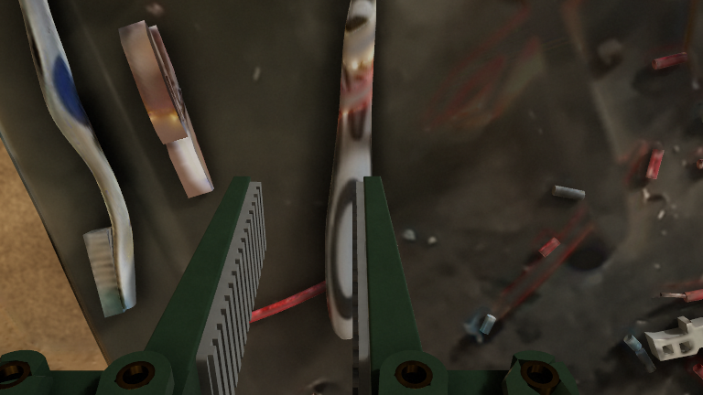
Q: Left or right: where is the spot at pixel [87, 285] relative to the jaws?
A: I'd say left.
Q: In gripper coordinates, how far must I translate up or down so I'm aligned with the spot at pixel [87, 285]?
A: It's 51 mm down.
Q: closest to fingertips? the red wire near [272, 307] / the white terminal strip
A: It would be the red wire.
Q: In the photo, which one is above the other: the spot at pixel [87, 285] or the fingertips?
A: The fingertips appear above the spot at pixel [87, 285] in the photo.
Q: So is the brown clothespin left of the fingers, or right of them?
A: Left, judging by the image.
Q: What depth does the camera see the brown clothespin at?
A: Estimated at 201 mm.
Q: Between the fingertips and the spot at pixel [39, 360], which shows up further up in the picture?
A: The fingertips are further up in the picture.
